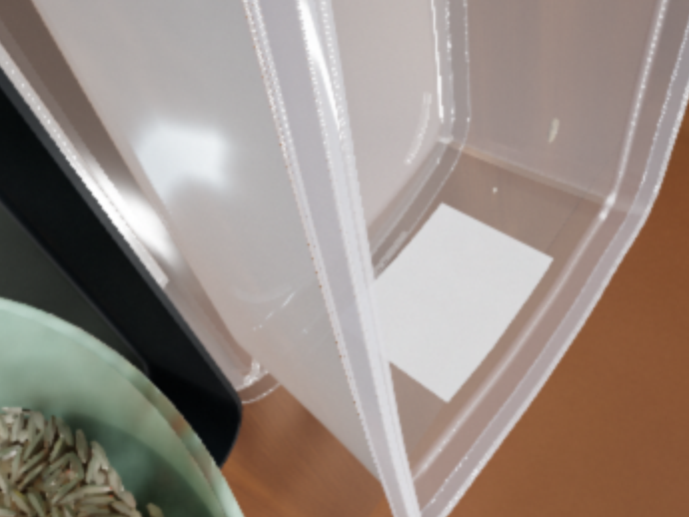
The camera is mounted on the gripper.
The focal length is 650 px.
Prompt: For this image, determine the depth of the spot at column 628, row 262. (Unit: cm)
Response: 59.1

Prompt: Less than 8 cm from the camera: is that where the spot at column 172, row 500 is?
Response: nope

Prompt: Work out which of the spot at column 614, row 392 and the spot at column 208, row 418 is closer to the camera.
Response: spot at column 208, row 418

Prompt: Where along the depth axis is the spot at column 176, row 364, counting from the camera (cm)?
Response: 21.4

